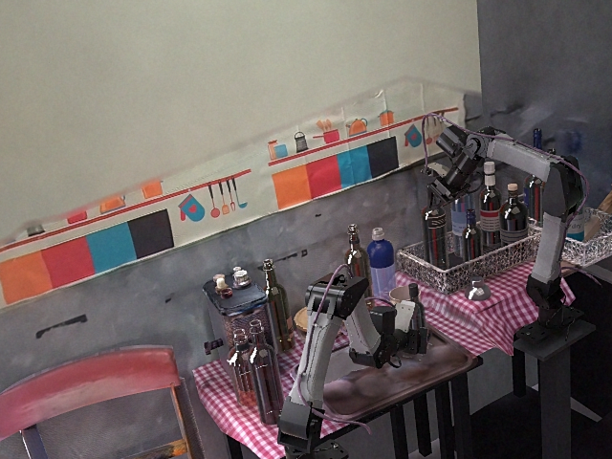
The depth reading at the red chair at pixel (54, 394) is 1.75 m.
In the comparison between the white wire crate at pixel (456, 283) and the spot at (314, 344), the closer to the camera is the spot at (314, 344).
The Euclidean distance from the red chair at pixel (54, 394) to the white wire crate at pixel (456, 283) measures 1.16 m.
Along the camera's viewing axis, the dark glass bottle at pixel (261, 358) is 1.67 m out.
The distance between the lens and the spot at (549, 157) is 1.74 m.
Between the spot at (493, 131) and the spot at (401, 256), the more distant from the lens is the spot at (401, 256).
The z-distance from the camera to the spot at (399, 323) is 1.86 m.
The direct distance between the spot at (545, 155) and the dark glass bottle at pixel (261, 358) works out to 0.83 m.
